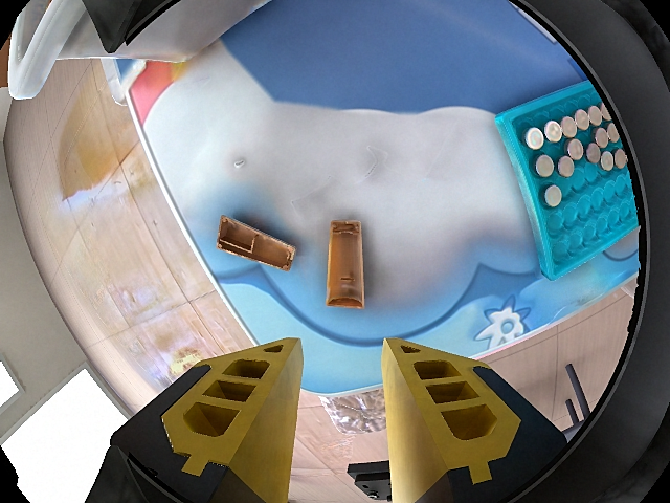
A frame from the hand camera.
Note to self: check how much farther the casing at (228, 240) is from the camera than the surface at (475, 371). Roughly is fine.
9 cm
Note to self: check how much farther the surface at (505, 159) is from the camera than the surface at (592, 422). Roughly is fine.
11 cm
Note to self: check how much farther the surface at (136, 274) is from the camera than the surface at (138, 95). Roughly is fine.
81 cm
